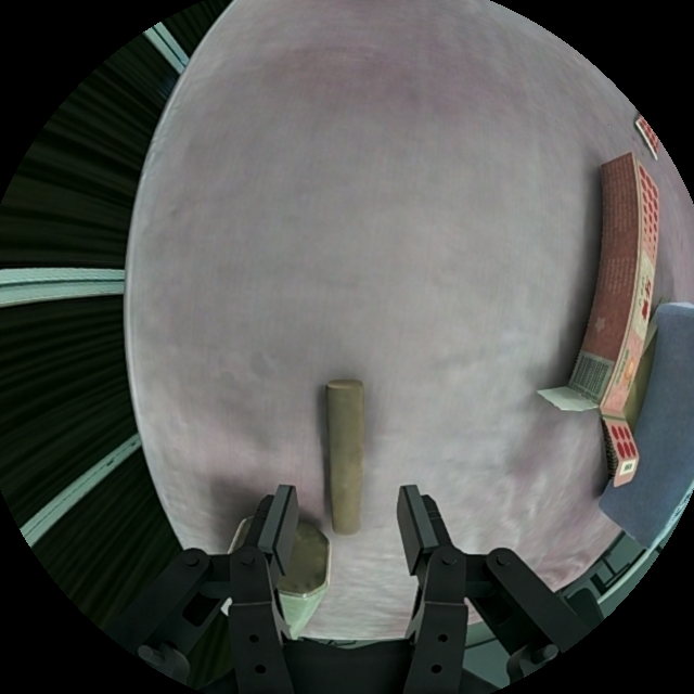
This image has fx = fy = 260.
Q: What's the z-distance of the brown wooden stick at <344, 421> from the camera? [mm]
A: 112 mm
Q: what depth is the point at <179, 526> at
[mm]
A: 151 mm
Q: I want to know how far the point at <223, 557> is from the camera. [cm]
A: 6.0 cm
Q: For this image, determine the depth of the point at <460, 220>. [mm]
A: 107 mm
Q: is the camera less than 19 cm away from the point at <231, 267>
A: Yes
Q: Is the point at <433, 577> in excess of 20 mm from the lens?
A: Yes
